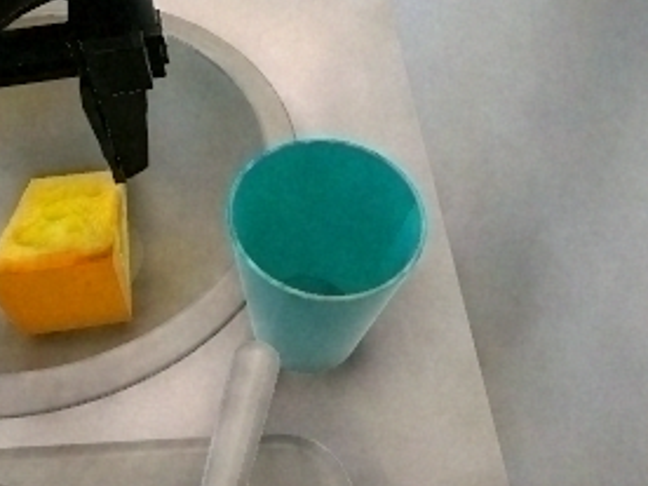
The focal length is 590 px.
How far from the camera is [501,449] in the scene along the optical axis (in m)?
0.148

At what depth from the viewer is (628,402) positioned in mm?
100

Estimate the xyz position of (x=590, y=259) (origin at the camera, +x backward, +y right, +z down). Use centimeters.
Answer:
(-11.1, 4.8, 0.3)

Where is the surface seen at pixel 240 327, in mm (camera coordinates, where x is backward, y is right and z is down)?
(-159, -23, 23)

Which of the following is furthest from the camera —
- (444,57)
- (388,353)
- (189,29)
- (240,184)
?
(189,29)

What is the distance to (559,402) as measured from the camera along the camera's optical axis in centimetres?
12.1

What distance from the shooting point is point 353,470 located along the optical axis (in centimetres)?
14.1

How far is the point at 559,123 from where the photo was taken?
0.121 meters

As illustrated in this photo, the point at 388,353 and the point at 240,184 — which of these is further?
the point at 388,353

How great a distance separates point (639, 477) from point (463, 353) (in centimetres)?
6.6

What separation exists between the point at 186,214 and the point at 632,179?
0.172m

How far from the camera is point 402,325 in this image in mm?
165

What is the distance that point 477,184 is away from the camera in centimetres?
16.0

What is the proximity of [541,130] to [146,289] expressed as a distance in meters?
0.153

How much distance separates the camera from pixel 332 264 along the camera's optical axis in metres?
0.161

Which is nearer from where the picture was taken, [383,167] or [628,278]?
[628,278]

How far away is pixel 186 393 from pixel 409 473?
0.059 metres
